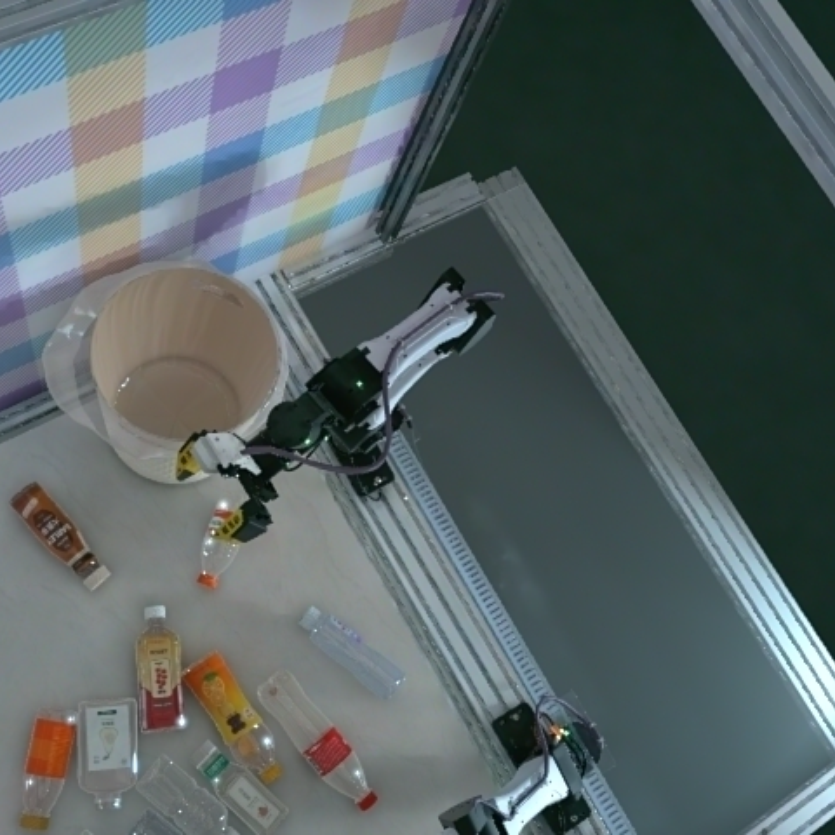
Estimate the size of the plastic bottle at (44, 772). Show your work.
True size ≈ 15.3 cm
Endpoints: (34, 819), (59, 708)
Size in the image = √((59 - 34)² + (819 - 708)²) = 114 px
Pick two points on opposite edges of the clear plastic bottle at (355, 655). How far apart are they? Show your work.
True size ≈ 16.4 cm
Endpoints: (313, 621), (397, 688)
Size in the image = √((397 - 313)² + (688 - 621)²) = 107 px
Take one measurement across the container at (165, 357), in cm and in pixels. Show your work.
True size ≈ 32.7 cm
Endpoints: (48, 389), (279, 327)
Size in the image = √((279 - 48)² + (389 - 327)²) = 239 px
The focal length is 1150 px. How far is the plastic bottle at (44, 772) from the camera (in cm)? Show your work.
Distance = focal length × true size / size in the image = 1150 × 15.3 / 114 = 154.3 cm
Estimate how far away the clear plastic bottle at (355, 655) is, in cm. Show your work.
Distance = focal length × true size / size in the image = 1150 × 16.4 / 107 = 176.3 cm
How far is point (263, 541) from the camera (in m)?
1.832
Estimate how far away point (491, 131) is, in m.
3.070
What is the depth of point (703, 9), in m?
1.139
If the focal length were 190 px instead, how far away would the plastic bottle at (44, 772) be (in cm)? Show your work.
Distance = focal length × true size / size in the image = 190 × 15.3 / 114 = 25.5 cm
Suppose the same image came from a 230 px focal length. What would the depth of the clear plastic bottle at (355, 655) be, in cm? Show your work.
Distance = focal length × true size / size in the image = 230 × 16.4 / 107 = 35.3 cm
